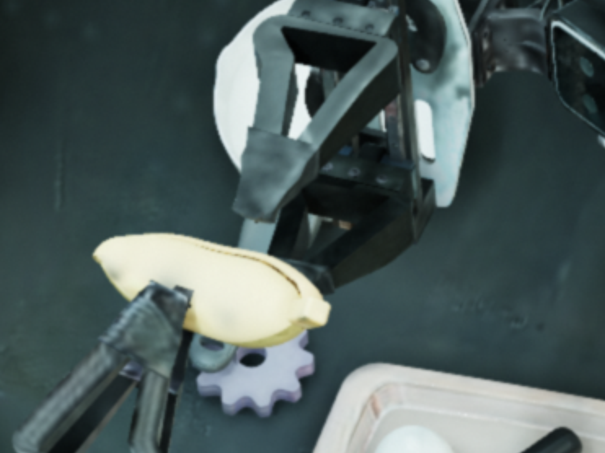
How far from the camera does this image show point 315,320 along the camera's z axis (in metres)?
1.116

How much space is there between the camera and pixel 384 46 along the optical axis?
3.805ft

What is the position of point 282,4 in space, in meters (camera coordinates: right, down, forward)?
(-0.009, -0.102, 1.508)

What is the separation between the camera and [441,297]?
1.463 m

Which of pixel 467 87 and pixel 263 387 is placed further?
pixel 263 387

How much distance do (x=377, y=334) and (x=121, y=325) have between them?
0.345m

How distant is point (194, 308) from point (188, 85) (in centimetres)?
41.3

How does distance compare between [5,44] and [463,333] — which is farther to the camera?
[5,44]

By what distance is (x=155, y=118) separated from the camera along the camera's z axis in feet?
5.009

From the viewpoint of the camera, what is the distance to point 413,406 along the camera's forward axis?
1.428 m

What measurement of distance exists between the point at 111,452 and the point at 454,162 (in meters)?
0.254

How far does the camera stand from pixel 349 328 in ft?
4.776

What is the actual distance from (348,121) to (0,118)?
0.411 metres

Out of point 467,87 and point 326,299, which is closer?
point 467,87

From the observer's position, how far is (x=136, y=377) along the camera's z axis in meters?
1.161

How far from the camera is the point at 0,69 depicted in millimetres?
1548

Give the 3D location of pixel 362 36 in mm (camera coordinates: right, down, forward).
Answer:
(21, -67, 1164)

